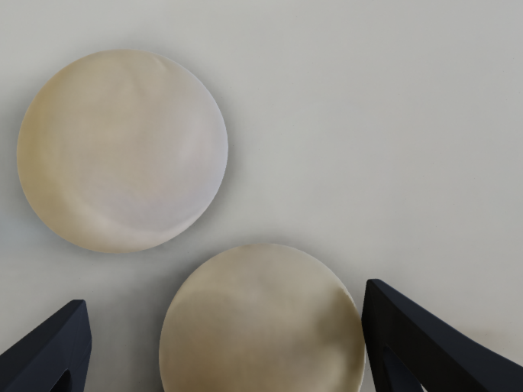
1. Quick one: depth of the point at <192, 151>?
A. 23.0 cm
B. 11.1 cm
C. 33.1 cm
D. 16.0 cm
B
2. Which direction along the image's vertical axis must the gripper shift to point at the point at <163, 186>?
A. up
B. down
A
3. Could you estimate how far the point at <92, 224> is from the fingertips of the gripper?
A. 2.2 cm
B. 0.8 cm
C. 3.8 cm
D. 1.3 cm
C
4. Tell me how much farther the gripper must advance to line up with the point at <163, 186>.
0.9 cm
5. Give the lateral move that would center the gripper on the point at <192, 151>.
left: 0.8 cm
